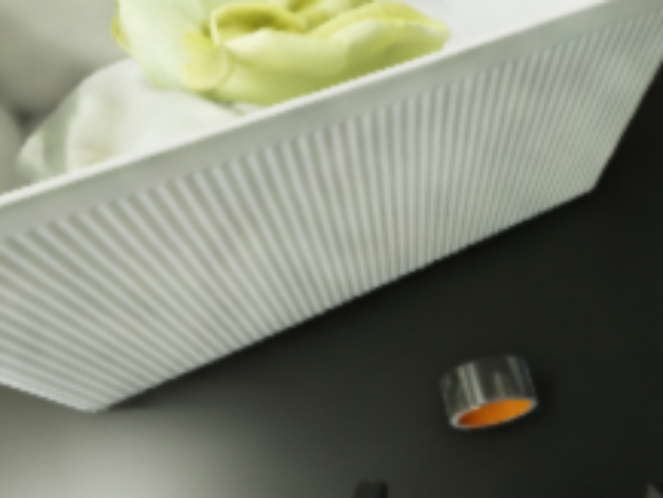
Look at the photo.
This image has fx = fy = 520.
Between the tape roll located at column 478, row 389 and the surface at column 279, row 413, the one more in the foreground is the tape roll located at column 478, row 389.
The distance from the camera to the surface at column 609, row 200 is 34.0cm.
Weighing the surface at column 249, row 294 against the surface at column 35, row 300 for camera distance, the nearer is the surface at column 35, row 300.
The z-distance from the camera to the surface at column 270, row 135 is 20.1cm.
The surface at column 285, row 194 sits 22.9cm from the camera.
